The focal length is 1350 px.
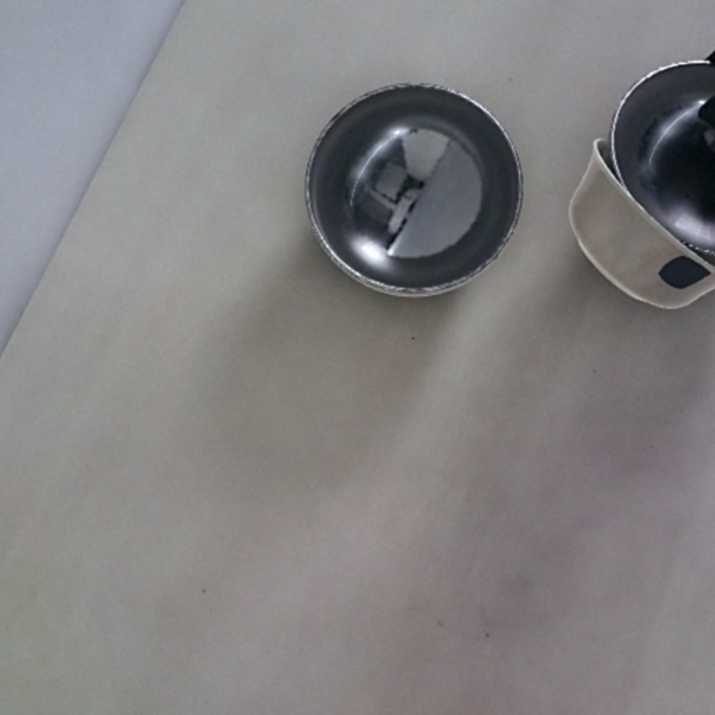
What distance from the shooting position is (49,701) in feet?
2.854

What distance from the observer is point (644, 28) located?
3.084 feet

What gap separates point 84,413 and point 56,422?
0.019 meters

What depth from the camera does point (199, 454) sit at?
0.896 metres

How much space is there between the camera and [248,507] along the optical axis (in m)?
0.889

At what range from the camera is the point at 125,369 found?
90.8 centimetres

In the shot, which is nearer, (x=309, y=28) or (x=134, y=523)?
(x=134, y=523)

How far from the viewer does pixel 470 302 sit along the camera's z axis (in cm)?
90.9

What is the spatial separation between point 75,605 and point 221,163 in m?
0.312

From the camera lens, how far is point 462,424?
0.894 metres

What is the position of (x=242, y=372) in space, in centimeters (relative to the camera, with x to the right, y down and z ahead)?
(-7.7, 1.0, 90.5)

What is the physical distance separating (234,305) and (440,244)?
14.4 centimetres

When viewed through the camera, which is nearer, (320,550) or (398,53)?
(320,550)

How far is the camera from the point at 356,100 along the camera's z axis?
2.845ft

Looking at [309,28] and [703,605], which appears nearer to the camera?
[703,605]

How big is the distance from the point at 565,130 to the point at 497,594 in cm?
31.9

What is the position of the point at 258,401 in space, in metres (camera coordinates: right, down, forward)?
(-0.066, 0.029, 0.901)

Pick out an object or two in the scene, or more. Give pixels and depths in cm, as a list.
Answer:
- white bowl [669,271]: 81.4 cm
